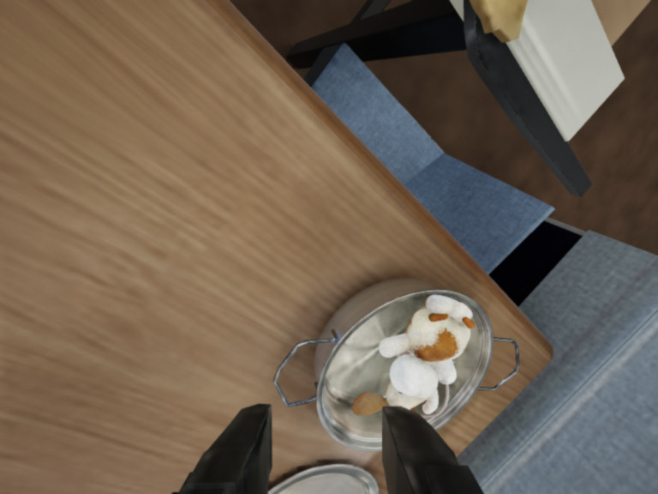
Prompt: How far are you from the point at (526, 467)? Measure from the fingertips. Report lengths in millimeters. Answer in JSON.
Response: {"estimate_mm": 203}

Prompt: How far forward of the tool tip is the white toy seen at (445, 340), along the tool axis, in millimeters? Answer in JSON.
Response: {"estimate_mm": 59}

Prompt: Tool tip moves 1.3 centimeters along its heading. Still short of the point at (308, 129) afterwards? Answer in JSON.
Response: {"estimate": true}

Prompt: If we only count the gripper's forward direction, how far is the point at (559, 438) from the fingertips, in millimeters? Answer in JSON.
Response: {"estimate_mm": 113}

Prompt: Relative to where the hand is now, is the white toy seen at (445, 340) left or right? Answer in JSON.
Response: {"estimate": "right"}

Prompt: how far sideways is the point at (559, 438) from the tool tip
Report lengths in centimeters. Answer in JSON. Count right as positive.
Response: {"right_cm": 15.7}

